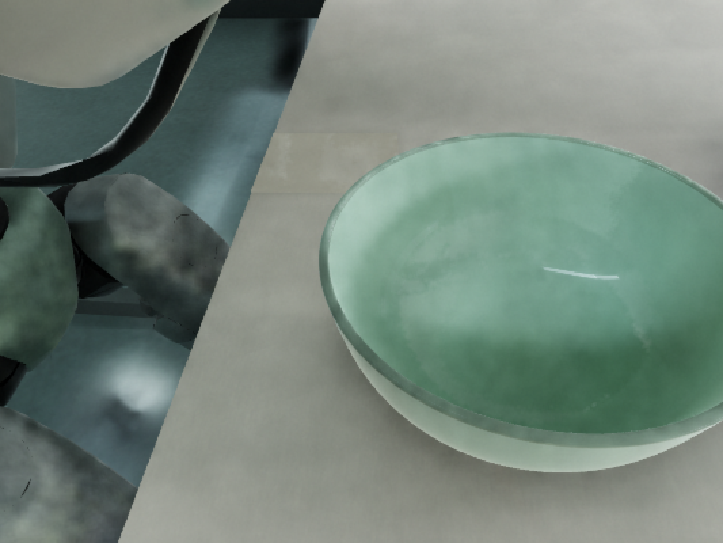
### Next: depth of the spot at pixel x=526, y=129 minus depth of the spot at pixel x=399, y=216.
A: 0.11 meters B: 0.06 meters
A

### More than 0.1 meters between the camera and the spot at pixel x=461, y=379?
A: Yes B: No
A

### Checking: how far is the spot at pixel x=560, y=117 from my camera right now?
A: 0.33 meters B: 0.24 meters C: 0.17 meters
A

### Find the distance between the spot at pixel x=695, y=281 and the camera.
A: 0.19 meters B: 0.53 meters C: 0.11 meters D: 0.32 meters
A

